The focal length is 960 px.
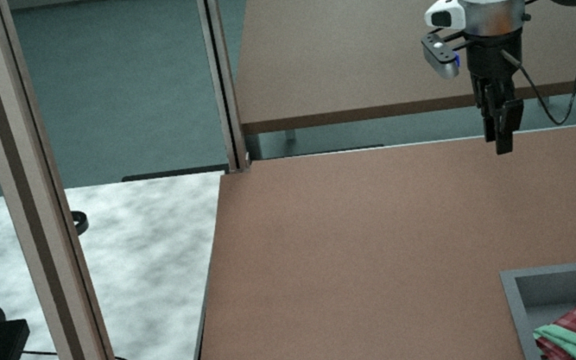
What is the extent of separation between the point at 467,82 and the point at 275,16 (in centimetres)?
84.0

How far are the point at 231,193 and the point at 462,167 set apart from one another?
0.50 meters

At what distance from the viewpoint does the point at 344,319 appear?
166.2 cm

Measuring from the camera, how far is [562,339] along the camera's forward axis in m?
1.46

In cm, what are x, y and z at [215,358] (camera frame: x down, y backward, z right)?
(30.1, -162.3, -12.2)

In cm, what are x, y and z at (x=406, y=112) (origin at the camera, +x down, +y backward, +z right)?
(-16.7, -238.5, 29.4)

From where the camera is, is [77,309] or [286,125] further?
[286,125]

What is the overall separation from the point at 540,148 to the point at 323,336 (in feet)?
2.43

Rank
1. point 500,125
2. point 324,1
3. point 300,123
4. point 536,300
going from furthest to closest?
point 324,1, point 300,123, point 536,300, point 500,125

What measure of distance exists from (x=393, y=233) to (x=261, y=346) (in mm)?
390

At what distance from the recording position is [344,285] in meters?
1.75

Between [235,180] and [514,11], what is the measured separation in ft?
3.35

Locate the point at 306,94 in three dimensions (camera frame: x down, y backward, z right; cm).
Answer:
(-22.2, -249.6, 4.7)

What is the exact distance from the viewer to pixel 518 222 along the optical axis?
1.84 meters

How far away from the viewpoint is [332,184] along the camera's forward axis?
207.3 cm

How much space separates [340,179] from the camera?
208.8 cm

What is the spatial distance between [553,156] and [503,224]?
281 mm

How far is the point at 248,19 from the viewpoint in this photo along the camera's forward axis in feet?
10.03

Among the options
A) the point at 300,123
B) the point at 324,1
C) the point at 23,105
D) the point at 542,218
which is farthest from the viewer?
the point at 324,1

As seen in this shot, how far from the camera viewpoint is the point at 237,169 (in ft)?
7.16

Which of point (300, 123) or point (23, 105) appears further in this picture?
point (300, 123)

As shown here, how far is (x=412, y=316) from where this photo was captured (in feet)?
5.39
